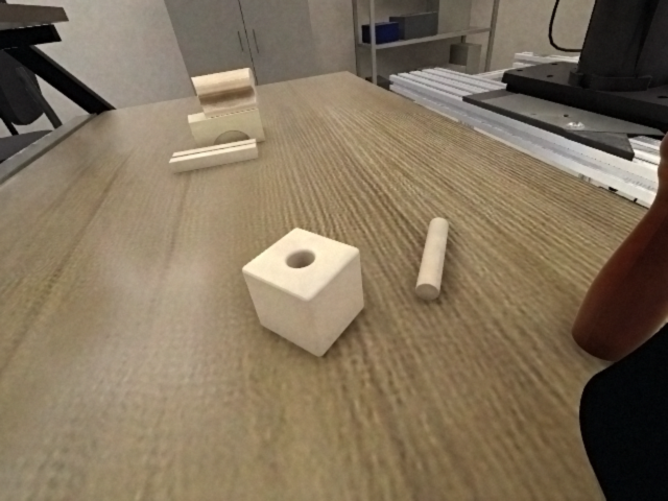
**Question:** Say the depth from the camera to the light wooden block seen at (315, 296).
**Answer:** About 4.0 inches

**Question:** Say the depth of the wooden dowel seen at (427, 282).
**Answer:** About 4.9 inches

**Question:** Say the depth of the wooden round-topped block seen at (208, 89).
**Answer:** About 10.9 inches

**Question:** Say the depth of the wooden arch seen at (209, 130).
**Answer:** About 11.6 inches

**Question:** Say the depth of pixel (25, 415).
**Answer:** About 4.3 inches

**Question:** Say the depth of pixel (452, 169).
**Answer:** About 8.8 inches

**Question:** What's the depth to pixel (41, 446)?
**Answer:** About 4.0 inches

